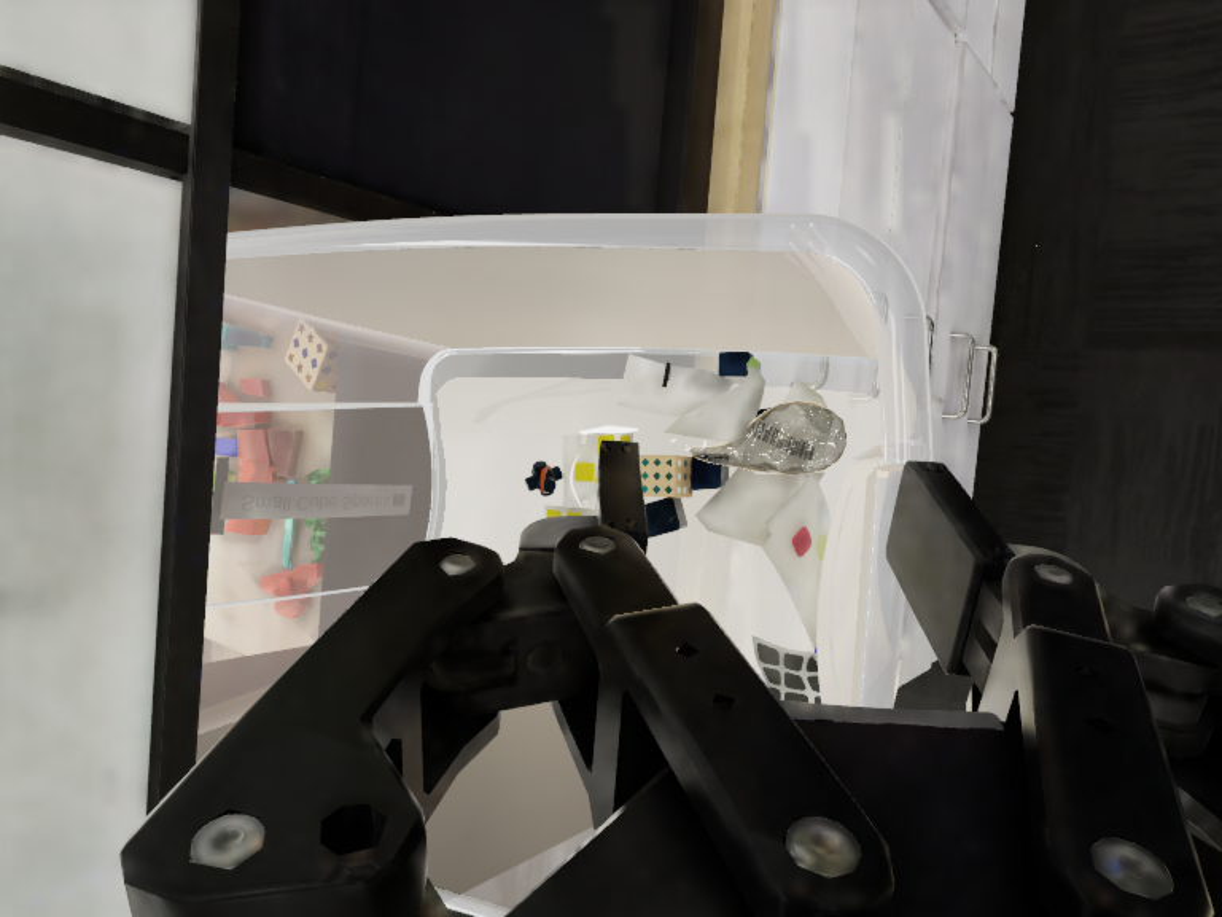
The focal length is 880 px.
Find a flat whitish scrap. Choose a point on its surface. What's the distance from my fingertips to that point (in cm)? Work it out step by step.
Where the fingertips would meet: at (762, 493), depth ≈ 17.0 cm
Flat whitish scrap: at (635, 395), depth ≈ 62.5 cm
Ahead = object depth - fingertip depth = 62.5 - 17.0 = 45.5 cm
Right of the fingertips ≈ -1.2 cm
Down from the fingertips ≈ -5.1 cm
Total distance = √(ahead² + right² + down²) = √(45.5² + (-1.2)² + (-5.1)²) = 45.8 cm
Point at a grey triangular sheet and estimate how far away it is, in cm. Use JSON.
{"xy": [723, 409], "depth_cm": 59.2}
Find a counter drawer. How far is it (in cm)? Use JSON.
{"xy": [931, 118], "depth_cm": 97.5}
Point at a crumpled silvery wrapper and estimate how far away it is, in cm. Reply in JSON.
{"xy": [813, 427], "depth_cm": 56.3}
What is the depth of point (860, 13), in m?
0.798
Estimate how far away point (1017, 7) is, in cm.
119.7
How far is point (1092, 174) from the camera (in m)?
1.268
